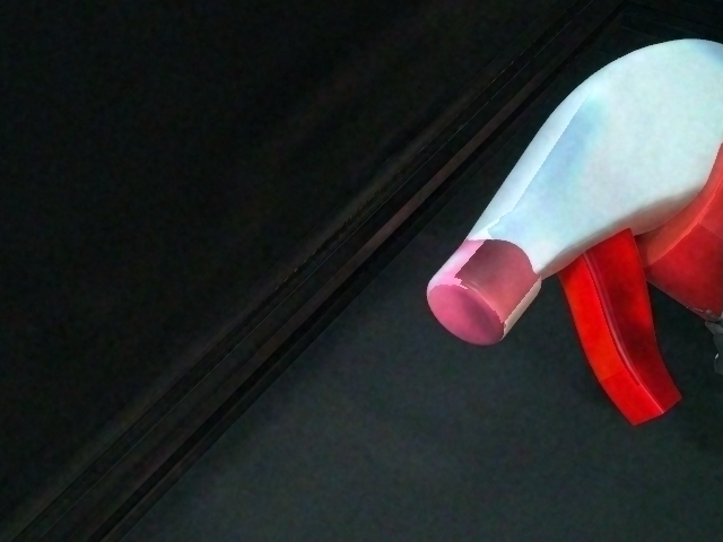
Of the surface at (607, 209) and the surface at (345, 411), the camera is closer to the surface at (607, 209).
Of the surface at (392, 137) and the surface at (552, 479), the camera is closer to the surface at (552, 479).
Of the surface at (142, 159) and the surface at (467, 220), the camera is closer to the surface at (142, 159).
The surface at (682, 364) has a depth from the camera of 10.8 inches.
